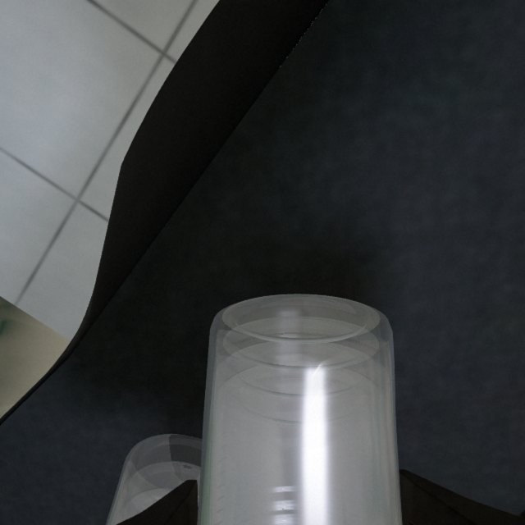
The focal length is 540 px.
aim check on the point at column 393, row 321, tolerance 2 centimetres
no
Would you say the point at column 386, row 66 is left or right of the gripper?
right
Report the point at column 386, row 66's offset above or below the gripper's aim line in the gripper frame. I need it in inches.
up by 4.5
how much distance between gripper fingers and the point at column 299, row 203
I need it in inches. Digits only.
3.3
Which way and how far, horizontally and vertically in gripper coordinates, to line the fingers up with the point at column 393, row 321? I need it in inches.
right by 1.4; up by 1.4
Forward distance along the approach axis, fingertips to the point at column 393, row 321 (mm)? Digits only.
44
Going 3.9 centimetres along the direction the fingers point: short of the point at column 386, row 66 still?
no
